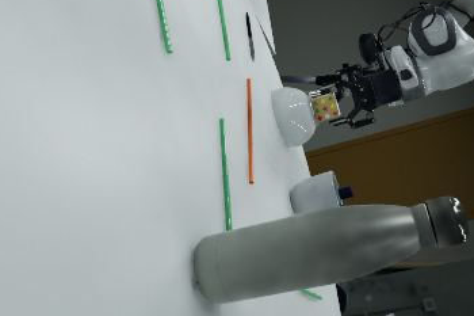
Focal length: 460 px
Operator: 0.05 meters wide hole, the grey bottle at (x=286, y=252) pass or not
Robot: no
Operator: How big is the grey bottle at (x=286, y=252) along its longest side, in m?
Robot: 0.220 meters
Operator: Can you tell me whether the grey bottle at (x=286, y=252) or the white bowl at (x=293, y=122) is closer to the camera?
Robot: the grey bottle
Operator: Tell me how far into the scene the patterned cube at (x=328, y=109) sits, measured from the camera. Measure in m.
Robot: 1.049 meters
